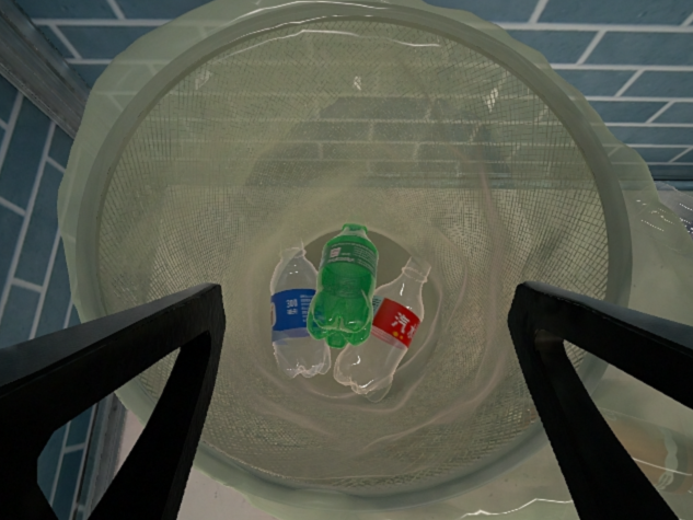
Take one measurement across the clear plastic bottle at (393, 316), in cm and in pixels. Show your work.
Actual span ≈ 15.6 cm
Edge pixels: (352, 390), (425, 260)
Apparent span = √((425 − 352)² + (390 − 260)²) = 149 px
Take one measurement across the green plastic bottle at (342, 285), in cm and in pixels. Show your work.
Actual span ≈ 5.9 cm
Edge pixels: (316, 281), (374, 290)
Apparent span = √((374 − 316)² + (290 − 281)²) = 59 px
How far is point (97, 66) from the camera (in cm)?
36.2
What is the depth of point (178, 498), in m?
0.074
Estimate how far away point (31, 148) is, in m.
0.359
